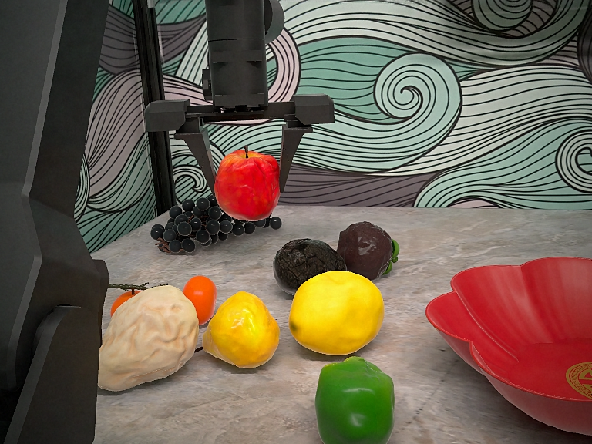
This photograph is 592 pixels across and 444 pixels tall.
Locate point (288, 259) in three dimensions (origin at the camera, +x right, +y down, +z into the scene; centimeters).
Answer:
(-0.7, 3.6, 54.2)

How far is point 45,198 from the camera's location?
0.237 meters

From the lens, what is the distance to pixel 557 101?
865 mm

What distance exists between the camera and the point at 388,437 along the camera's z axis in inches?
12.79

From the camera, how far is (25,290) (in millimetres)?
206

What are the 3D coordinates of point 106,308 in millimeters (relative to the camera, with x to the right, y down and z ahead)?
(-190, 87, 563)

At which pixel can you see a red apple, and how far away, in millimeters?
(257, 185), 569 millimeters

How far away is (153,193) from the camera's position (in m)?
1.021

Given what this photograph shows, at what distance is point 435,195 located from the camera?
3.070 feet

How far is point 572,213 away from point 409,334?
489 millimetres

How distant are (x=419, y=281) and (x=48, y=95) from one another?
448mm

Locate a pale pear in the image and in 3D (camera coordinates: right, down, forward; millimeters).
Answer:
(158, 342), at (-98, 86, 400)

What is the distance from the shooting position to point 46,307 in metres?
0.216

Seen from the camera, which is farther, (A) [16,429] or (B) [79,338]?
(B) [79,338]

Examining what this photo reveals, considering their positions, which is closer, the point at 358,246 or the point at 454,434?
the point at 454,434

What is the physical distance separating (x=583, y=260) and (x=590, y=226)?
0.318 m

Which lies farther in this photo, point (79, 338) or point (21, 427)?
point (79, 338)

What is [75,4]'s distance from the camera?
25.8cm

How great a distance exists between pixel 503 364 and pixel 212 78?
372 mm

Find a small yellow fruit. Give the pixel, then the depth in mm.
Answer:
(242, 338), 412 mm
